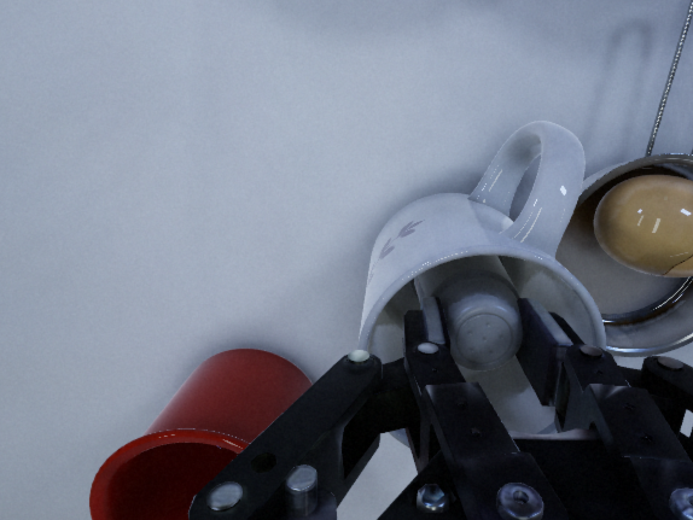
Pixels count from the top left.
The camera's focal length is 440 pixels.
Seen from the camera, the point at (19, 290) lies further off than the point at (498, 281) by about 10.3 cm.
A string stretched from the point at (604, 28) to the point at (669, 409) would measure 16.9 cm.
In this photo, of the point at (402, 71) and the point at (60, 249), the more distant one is the point at (60, 249).
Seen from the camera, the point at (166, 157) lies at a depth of 22.9 cm.
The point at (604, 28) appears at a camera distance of 19.0 cm.
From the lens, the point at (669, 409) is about 10.3 cm away.
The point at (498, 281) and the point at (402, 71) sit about 11.0 cm from each other.
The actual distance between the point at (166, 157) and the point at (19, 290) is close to 11.5 cm.
